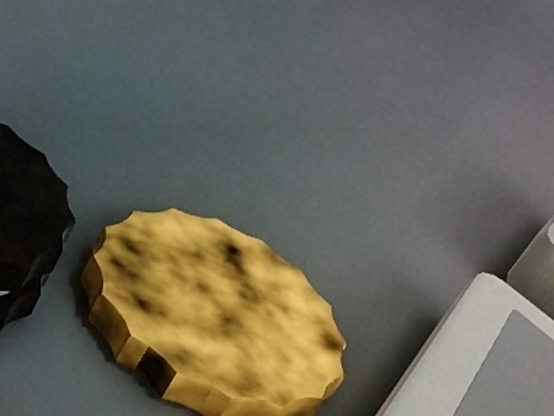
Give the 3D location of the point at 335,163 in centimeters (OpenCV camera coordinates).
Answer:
(1.4, -1.1, 30.6)

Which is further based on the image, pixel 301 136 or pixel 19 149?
pixel 301 136

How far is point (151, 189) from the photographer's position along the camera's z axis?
0.257 metres

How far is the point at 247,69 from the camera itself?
1.067 feet

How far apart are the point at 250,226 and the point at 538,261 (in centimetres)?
6.7

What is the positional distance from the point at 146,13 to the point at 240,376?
0.460ft

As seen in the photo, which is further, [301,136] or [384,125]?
[384,125]

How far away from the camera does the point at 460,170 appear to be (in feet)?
1.106

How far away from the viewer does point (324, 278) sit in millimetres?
262

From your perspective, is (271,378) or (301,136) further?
(301,136)

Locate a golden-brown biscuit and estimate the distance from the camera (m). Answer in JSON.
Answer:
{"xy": [159, 297], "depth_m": 0.217}

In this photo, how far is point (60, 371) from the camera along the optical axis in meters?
0.201

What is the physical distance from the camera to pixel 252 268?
0.781 feet

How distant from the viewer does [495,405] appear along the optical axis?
223 millimetres

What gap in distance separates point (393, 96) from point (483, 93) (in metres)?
0.047

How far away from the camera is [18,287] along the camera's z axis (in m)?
0.193

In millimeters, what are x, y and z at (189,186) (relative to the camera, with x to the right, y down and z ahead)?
(-19, -5, 265)

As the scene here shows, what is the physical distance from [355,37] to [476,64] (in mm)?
51
